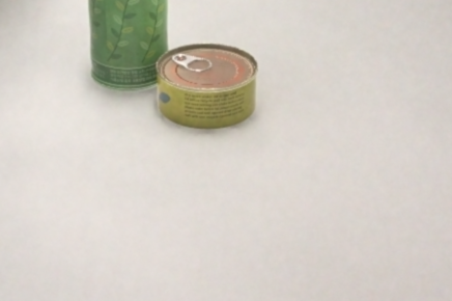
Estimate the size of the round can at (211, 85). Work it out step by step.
Actual span ≈ 7.2 cm
Opposite edges: (157, 85), (257, 85)
Span in pixels = 257 − 157 = 100 px
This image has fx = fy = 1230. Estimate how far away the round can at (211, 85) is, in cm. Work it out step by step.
Distance from the camera = focal length × actual span / span in pixels = 1230 × 7.2 / 100 = 88.6 cm
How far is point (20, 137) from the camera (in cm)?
88.6
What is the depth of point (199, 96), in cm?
87.9
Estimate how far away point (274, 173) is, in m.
0.837
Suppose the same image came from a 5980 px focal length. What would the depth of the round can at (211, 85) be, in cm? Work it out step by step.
Distance from the camera = focal length × actual span / span in pixels = 5980 × 7.2 / 100 = 430.6 cm
